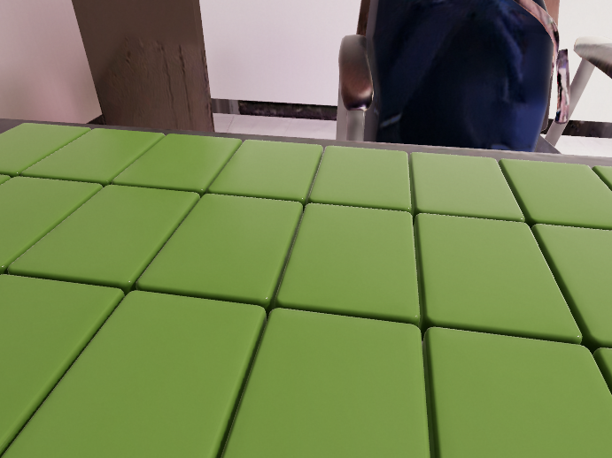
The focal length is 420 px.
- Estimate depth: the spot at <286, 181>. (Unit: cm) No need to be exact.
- 15 centimetres.
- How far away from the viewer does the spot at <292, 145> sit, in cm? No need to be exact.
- 18 centimetres.
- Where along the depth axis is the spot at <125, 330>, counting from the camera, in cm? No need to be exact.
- 9 centimetres.
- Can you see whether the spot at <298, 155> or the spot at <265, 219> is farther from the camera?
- The spot at <298, 155>.
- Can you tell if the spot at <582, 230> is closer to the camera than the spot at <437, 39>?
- Yes.
